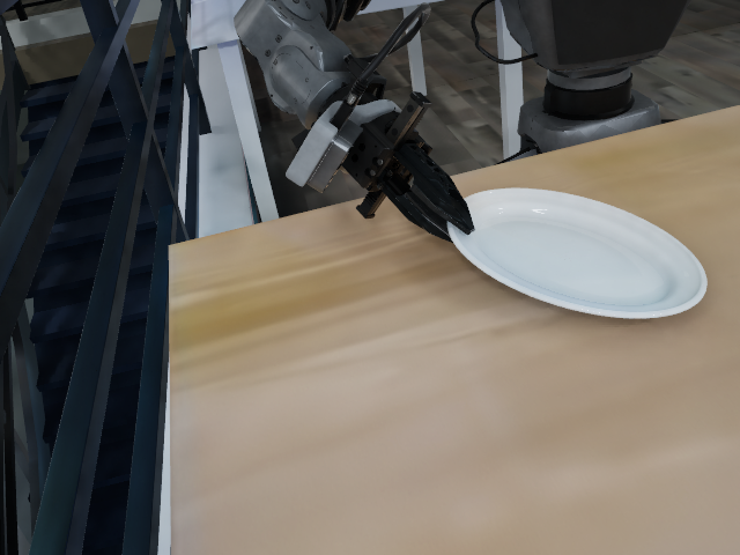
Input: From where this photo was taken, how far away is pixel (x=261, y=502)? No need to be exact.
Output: Approximately 37 cm.
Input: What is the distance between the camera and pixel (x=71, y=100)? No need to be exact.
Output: Depth: 93 cm.
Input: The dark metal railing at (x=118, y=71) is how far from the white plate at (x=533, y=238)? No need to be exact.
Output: Roughly 106 cm in a straight line.
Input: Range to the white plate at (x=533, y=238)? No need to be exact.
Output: The depth is 51 cm.
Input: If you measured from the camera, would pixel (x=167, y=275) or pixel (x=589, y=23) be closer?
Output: Pixel (x=589, y=23) is the nearer one.
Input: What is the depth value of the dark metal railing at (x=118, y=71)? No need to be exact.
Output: Maybe 133 cm.
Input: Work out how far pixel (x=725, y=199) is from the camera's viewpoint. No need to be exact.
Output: 56 cm from the camera.
